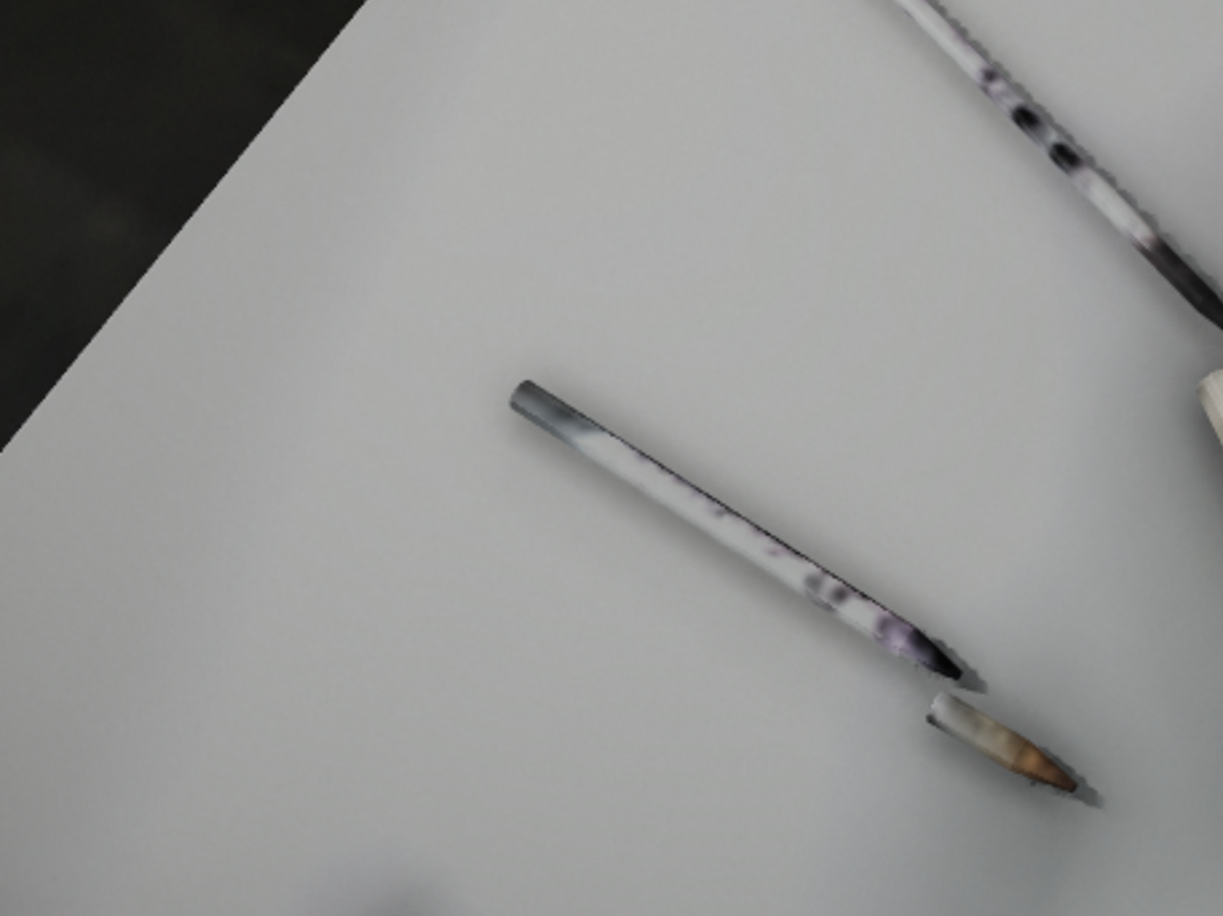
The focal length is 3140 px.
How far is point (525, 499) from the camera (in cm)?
71.6
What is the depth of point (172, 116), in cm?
199.4
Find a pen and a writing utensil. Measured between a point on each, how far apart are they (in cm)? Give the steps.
Pen: pixel (707, 520), depth ~ 70.3 cm
Writing utensil: pixel (956, 724), depth ~ 67.9 cm
Difference in the image plane ~ 6.9 cm
Depth difference = 70.3 - 67.9 = 2.4 cm
Distance = sqrt(difference in the image plane**2 + depth difference**2) = sqrt(6.9**2 + 2.4**2) = 7.3 cm
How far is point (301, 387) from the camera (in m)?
0.731
